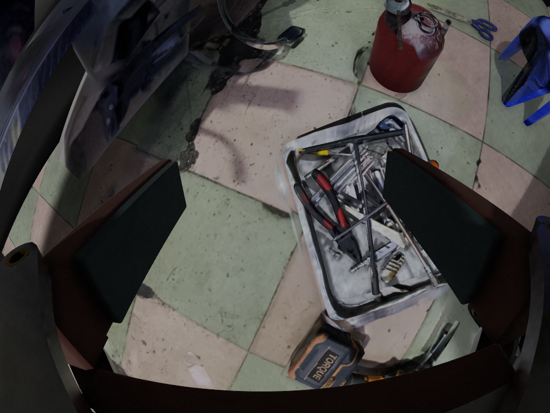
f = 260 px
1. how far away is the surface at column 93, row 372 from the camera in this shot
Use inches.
1.5 in
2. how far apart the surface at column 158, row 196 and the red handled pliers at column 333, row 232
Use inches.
15.6 in
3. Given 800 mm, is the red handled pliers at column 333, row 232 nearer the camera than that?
yes
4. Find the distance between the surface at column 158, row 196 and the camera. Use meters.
0.075 m
